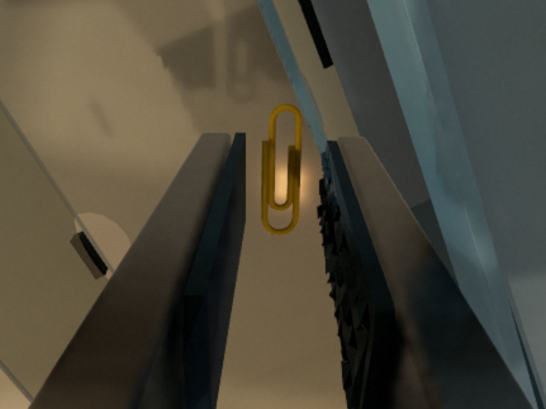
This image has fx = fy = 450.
Measured point to point, pixel (100,302) and the yellow paper clip at (267,165) are 5.7 centimetres apart.
As far as I can tell, the yellow paper clip at (267,165) is 9.5 centimetres from the camera.
Comparing how far pixel (345,352) and pixel (495,402) are from the camera, the nearer is pixel (495,402).
The camera is separated from pixel (520,50) by 4.9 centimetres.
From pixel (441,362) to pixel (495,402) it is 0.5 centimetres.
The depth at pixel (455,313) is 4.2 centimetres.
The camera is separated from pixel (100,302) by 4.2 centimetres.
